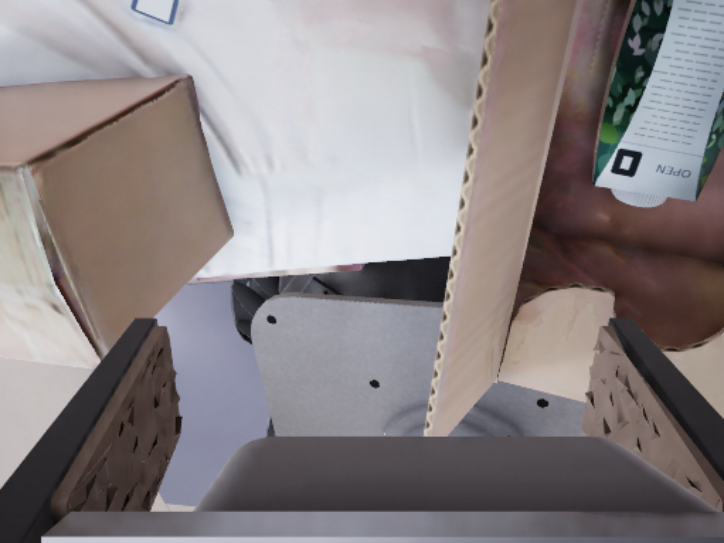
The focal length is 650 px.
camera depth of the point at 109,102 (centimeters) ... 36
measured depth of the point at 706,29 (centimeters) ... 25
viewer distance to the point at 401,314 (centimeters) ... 68
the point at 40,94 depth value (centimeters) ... 40
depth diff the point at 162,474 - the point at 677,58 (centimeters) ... -14
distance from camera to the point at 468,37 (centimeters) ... 33
